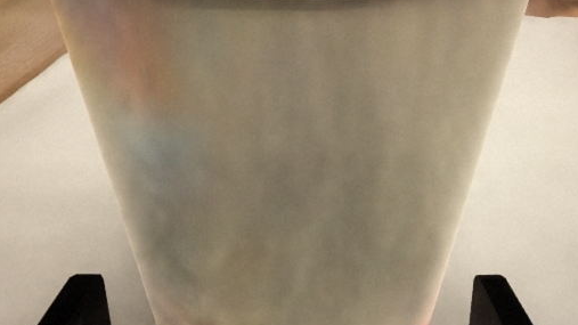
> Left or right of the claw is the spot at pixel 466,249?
Right.
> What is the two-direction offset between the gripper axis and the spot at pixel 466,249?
Right 5.6 cm / down 1.4 cm.
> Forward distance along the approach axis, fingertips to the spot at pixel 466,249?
4.0 cm.
